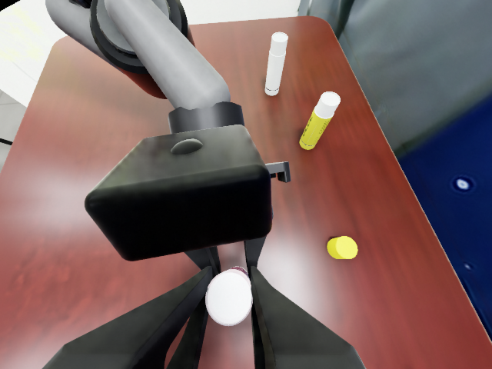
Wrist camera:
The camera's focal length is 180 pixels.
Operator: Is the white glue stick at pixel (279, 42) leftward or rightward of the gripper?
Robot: right
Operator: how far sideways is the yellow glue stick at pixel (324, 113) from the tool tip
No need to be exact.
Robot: right by 10 cm
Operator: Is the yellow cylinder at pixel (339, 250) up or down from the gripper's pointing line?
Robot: down
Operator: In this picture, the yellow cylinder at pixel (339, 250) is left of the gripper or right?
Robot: right
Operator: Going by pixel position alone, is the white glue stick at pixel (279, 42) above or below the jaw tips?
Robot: above
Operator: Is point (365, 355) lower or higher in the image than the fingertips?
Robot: lower
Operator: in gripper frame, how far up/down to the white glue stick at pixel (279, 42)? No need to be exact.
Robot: up by 22 cm
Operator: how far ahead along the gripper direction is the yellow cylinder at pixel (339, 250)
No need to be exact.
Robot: around 9 cm
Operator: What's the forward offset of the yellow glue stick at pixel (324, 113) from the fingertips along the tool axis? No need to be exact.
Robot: around 13 cm
